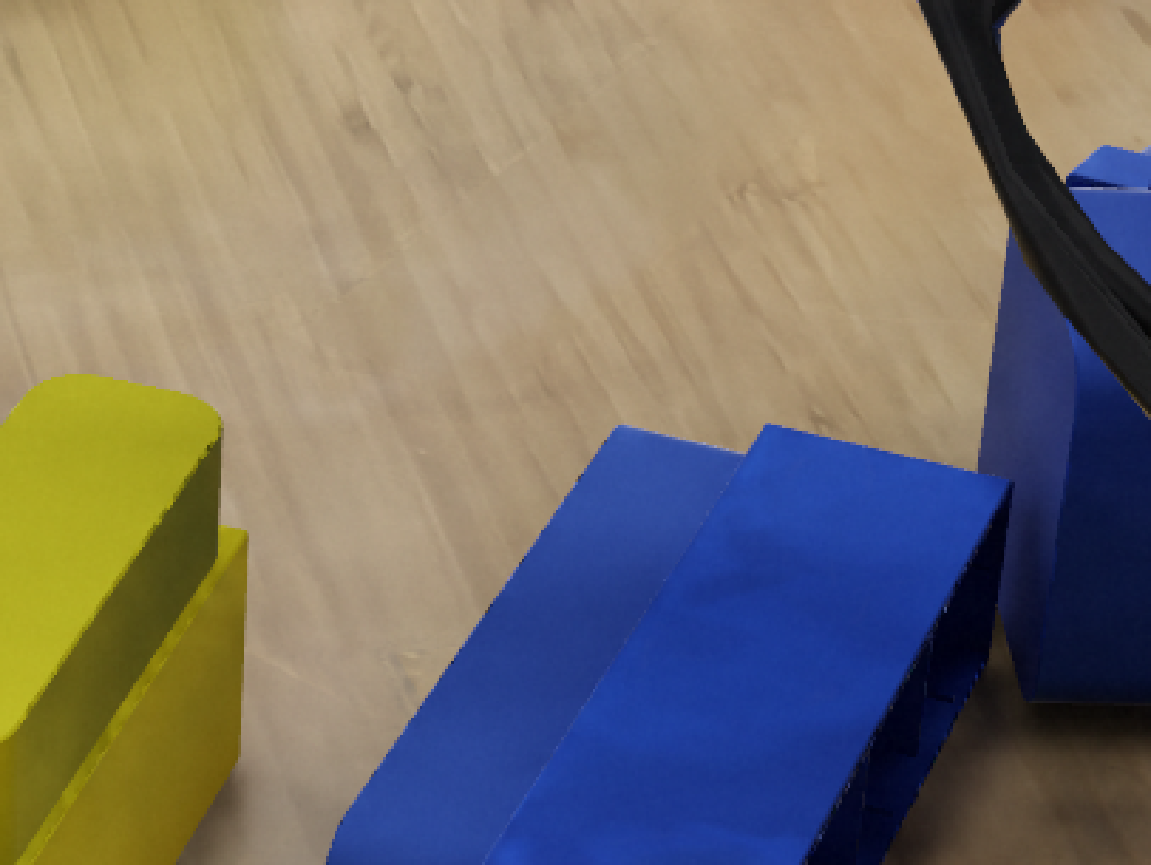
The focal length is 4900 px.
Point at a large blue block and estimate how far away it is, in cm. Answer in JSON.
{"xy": [735, 625], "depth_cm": 67.2}
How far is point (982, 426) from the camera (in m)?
0.783
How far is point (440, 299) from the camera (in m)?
0.808
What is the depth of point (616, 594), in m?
0.680
